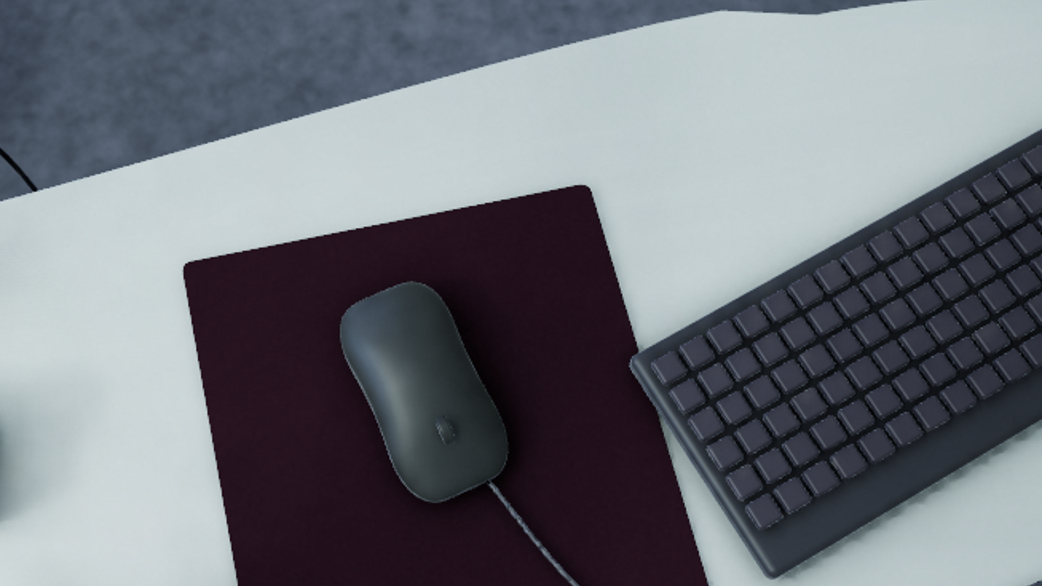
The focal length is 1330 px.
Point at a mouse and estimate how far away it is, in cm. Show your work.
Location: (391, 369)
Edge pixels: (379, 292), (469, 490)
Apparent size = sqrt((469 - 379)^2 + (490 - 292)^2) = 217 px
Actual size: about 12.7 cm
Depth = focal length * actual size / apparent size = 1330 * 12.7 / 217 = 77.8 cm
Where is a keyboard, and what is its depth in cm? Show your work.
Location: (889, 340)
Edge pixels: (838, 241), (964, 466)
Apparent size = sqrt((964 - 838)^2 + (466 - 241)^2) = 258 px
Actual size: about 15.0 cm
Depth = focal length * actual size / apparent size = 1330 * 15.0 / 258 = 77.3 cm
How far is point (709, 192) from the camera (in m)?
0.838
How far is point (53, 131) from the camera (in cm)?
170.2
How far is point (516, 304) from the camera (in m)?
0.813
